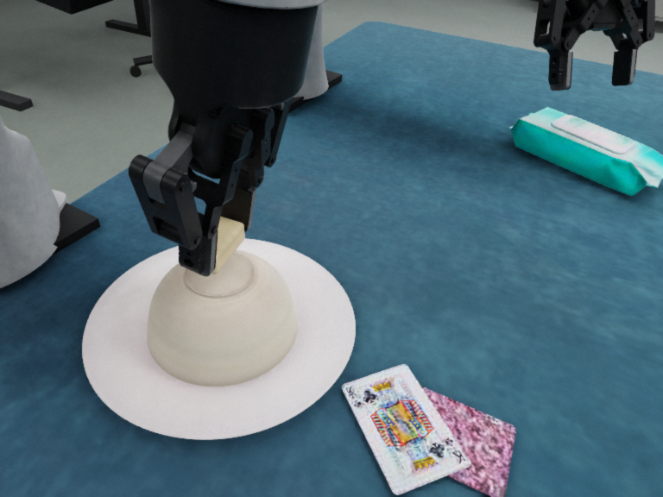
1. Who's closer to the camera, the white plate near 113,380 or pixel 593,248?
white plate near 113,380
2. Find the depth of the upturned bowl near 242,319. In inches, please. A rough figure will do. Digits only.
13
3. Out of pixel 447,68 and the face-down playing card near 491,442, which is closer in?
face-down playing card near 491,442
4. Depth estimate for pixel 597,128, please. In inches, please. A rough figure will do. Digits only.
26
